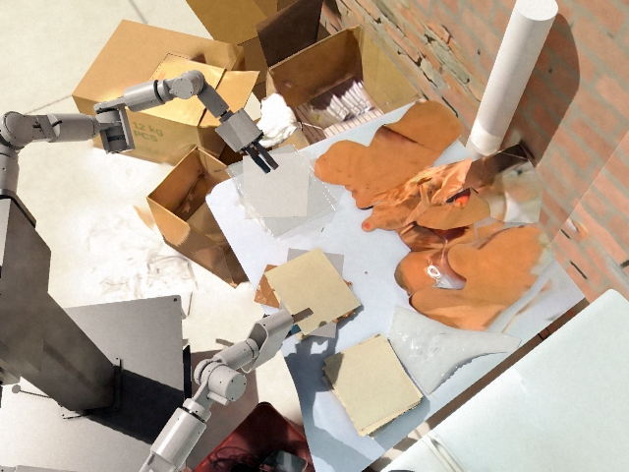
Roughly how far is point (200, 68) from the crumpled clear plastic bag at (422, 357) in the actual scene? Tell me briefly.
Somewhere around 1.62 meters.
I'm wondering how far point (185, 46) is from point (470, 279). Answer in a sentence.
I'd say 1.66 meters.
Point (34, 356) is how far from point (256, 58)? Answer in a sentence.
That's roughly 2.06 meters.
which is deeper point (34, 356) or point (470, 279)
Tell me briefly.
Point (470, 279), by depth.
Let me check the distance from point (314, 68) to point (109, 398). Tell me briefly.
About 1.40 meters apart.
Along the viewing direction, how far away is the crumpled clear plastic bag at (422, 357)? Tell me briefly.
Around 1.52 meters.
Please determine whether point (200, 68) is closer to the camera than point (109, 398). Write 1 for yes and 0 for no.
0
